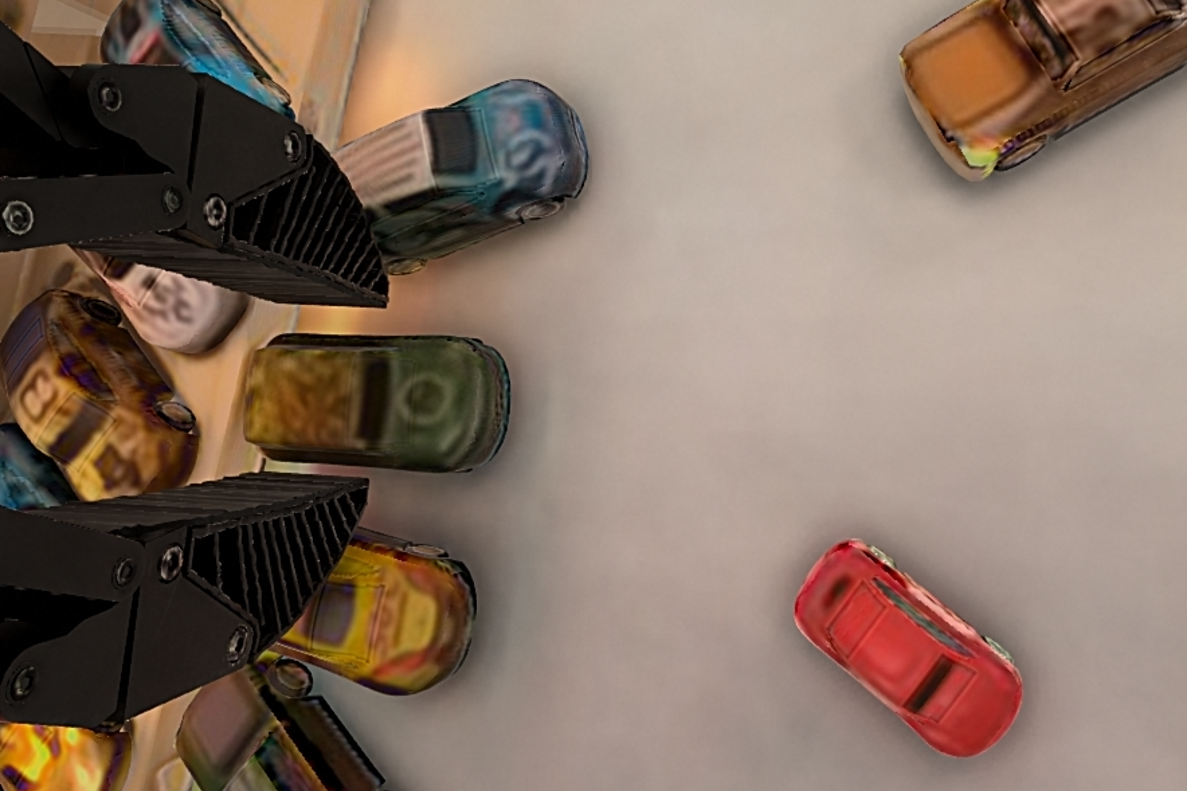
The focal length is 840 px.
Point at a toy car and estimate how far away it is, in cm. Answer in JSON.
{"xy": [512, 169], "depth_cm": 18.7}
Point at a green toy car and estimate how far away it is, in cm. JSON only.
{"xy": [357, 395], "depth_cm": 18.4}
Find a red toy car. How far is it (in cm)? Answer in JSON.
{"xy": [937, 654], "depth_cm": 14.4}
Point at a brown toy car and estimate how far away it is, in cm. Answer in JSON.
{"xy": [1027, 53], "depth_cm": 15.1}
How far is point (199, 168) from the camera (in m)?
0.124
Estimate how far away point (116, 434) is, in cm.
19.9
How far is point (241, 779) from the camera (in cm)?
18.1
